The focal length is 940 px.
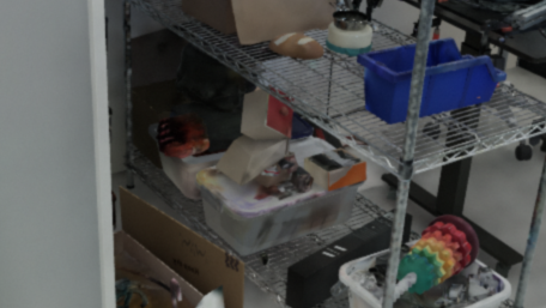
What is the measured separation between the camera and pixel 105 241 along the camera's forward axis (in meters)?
1.72

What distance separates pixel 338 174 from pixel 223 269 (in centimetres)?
61.3

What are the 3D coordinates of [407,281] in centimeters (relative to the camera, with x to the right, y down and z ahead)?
(32.8, 30.9, 228.6)

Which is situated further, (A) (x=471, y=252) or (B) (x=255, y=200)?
(B) (x=255, y=200)

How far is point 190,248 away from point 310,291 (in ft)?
1.23

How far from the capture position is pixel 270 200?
2669 mm

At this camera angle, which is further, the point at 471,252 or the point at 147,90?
the point at 147,90

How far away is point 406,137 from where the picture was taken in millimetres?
1968

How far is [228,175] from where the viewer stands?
269.0 cm

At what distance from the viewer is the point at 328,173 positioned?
2671 millimetres

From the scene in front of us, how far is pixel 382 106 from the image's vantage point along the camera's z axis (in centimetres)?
216.2

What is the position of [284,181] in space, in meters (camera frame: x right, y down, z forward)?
(0.033, 0.081, 2.764)

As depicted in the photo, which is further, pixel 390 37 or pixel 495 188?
pixel 495 188

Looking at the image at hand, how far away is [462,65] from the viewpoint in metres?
2.17

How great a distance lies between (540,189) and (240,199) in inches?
32.66

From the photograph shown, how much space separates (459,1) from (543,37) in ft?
1.02

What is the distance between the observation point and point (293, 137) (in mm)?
2949
